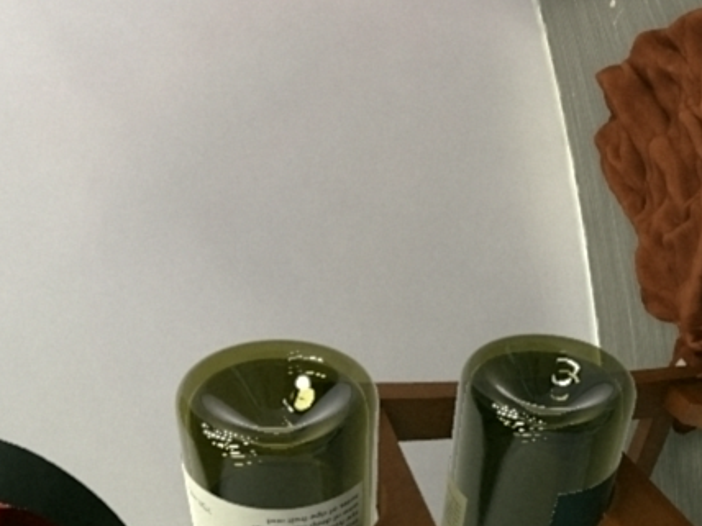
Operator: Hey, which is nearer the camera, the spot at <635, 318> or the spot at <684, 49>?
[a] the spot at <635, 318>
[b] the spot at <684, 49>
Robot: [b] the spot at <684, 49>
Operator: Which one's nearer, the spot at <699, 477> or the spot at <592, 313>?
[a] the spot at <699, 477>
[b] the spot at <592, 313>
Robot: [a] the spot at <699, 477>
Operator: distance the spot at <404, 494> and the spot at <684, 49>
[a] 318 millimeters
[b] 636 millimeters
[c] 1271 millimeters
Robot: [a] 318 millimeters
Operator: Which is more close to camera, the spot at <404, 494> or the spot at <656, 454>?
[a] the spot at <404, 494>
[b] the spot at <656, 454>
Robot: [a] the spot at <404, 494>
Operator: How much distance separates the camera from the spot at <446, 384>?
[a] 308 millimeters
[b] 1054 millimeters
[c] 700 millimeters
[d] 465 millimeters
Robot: [a] 308 millimeters
